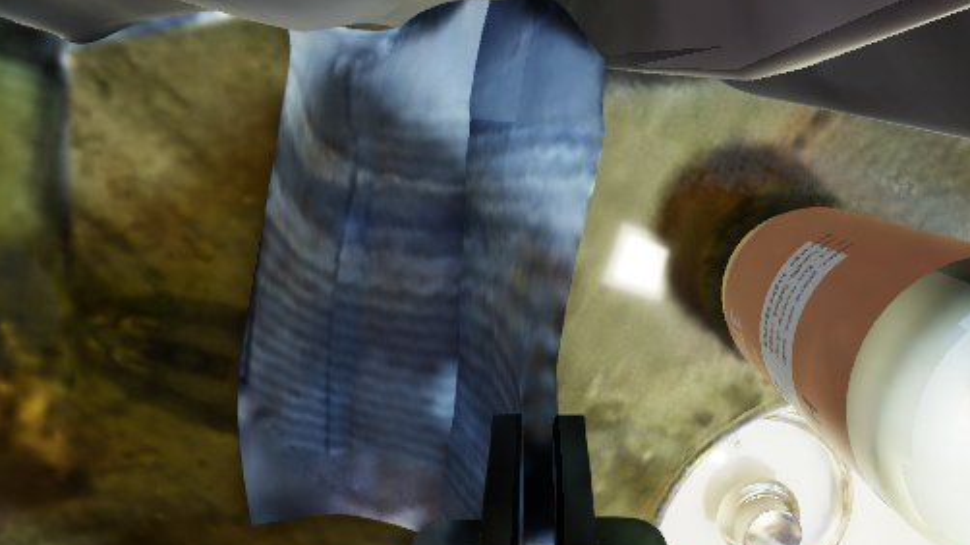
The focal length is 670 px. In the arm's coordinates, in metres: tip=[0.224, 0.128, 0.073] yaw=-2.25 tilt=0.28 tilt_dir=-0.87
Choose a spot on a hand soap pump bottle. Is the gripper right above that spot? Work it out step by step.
Hand soap pump bottle: pixel (818, 308)
Spot straight below the gripper: (525, 321)
Gap right in the image ~ 0.072 m
Gap up in the image ~ 0.025 m
Image right, in the arm's axes = (cos(yaw), sin(yaw)) = (cos(-2.25), sin(-2.25)) = (-0.628, -0.778)
Image up, in the arm's axes = (-sin(yaw), cos(yaw)) = (0.778, -0.628)
Move = gap right * image right + gap up * image up = 0.072 * (-0.628, -0.778) + 0.025 * (0.778, -0.628) = (-0.026, -0.072) m
Goal = tip + move = (0.224, 0.128) + (-0.026, -0.072) = (0.198, 0.056) m
Length of the move = sqrt((-0.026)**2 + (-0.072)**2) = 0.077 m
Lined up (within 0.02 m)? 0.077 >= 0.02, so no
